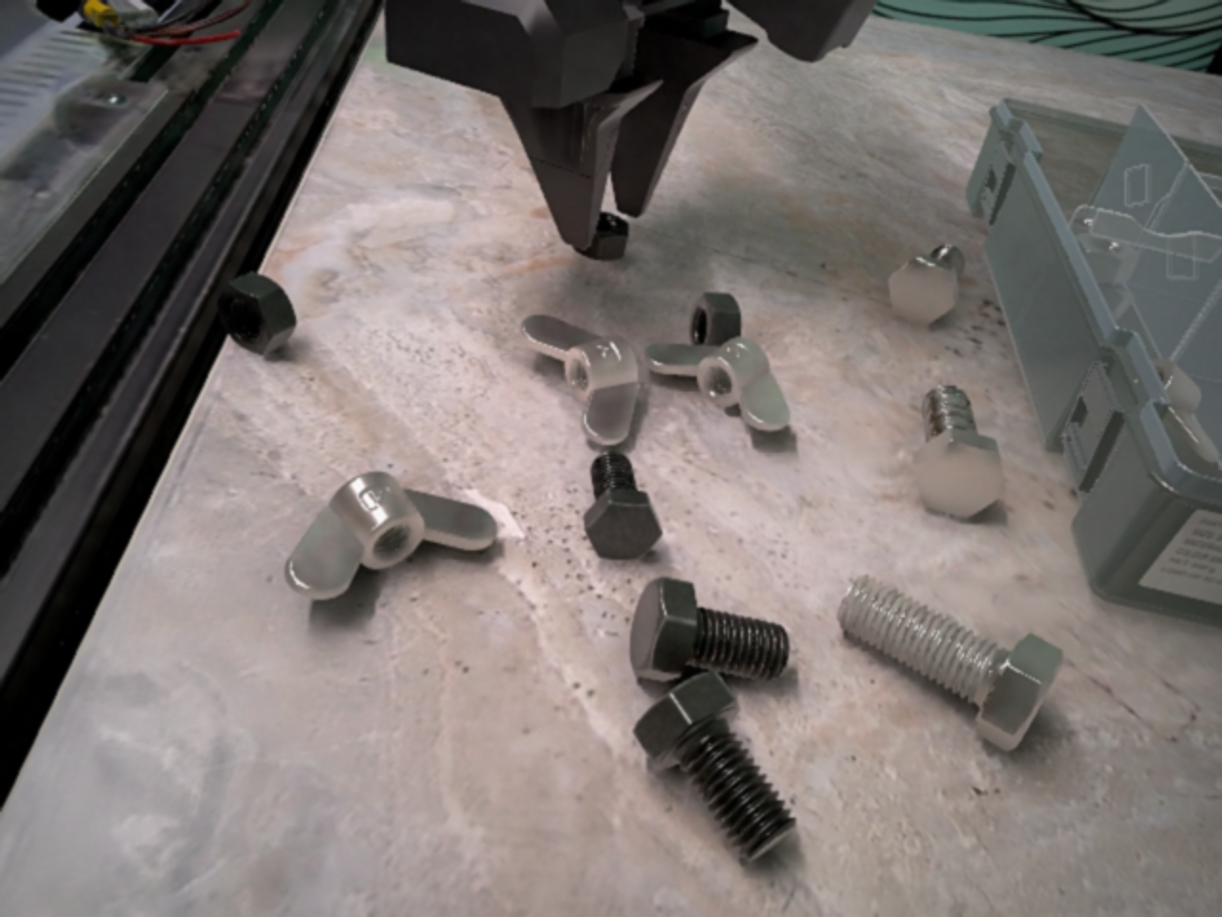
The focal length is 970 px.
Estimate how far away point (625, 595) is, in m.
0.244
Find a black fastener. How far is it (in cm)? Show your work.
Position in the image: (239, 308)
Endpoints: (238, 277), (274, 349)
Size in pixels = sqrt((274 - 238)**2 + (349 - 277)**2) = 80 px
Actual size ~ 2.3 cm
Distance = focal length * actual size / size in pixels = 970 * 2.3 / 80 = 27.9 cm
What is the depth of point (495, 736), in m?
0.206
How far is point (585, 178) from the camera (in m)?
0.336
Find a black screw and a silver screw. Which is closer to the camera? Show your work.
Black screw: at (739, 789), depth ~ 18.9 cm
Silver screw: at (1039, 661), depth ~ 21.6 cm
Depths: 18.9 < 21.6
Closer: black screw
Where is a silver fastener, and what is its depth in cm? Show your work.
Position in the image: (379, 522)
Endpoints: (365, 474), (394, 563)
Size in pixels = sqrt((394 - 365)**2 + (563 - 474)**2) = 94 px
Actual size ~ 2.3 cm
Distance = focal length * actual size / size in pixels = 970 * 2.3 / 94 = 23.7 cm
